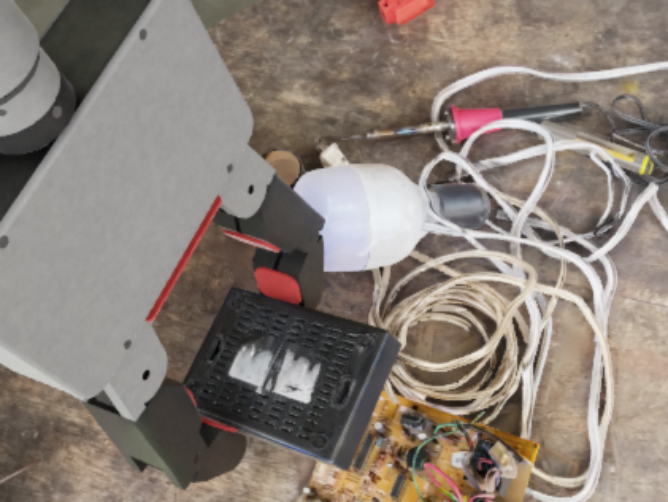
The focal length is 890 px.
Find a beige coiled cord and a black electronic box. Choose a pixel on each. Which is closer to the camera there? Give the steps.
Beige coiled cord: at (483, 293), depth ≈ 69.8 cm
Black electronic box: at (305, 356), depth ≈ 60.2 cm
Comparison: 60.2 < 69.8
Closer: black electronic box
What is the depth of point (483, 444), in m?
0.630
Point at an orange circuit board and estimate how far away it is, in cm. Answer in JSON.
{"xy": [422, 498], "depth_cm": 63.3}
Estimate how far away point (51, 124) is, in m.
0.361
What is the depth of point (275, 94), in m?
0.814
